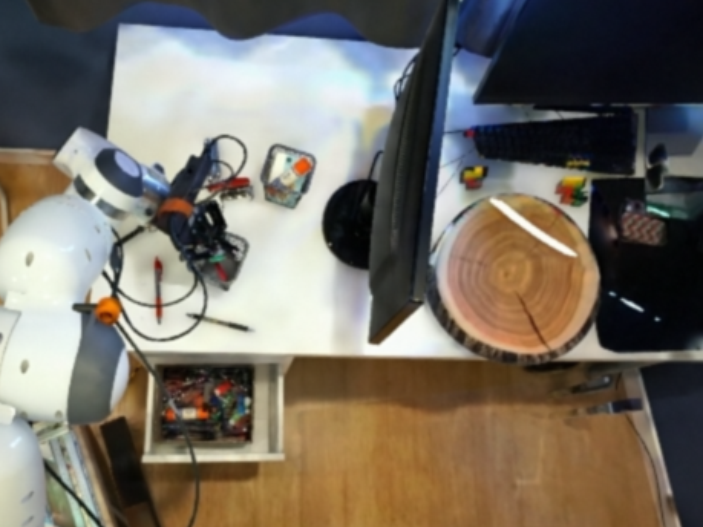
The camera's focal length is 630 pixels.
> Distance of the large black monitor at (657, 46) from camera < 0.8 metres? (yes/no)
no
> How far does the camera sit from the black keyboard at (573, 141)?
1.50 metres
> How far into the scene is pixel (452, 34), counting from the camera?
1.04 metres
> Need depth of the flat black slab at (683, 296) from the camera.
1.45 metres
> What's farther from the viewpoint: pixel (336, 360) or pixel (547, 71)?
pixel (336, 360)
> Estimate how far the large black monitor at (657, 46) lies from the flat black slab at (683, 296) in the physical scene.
0.54 metres
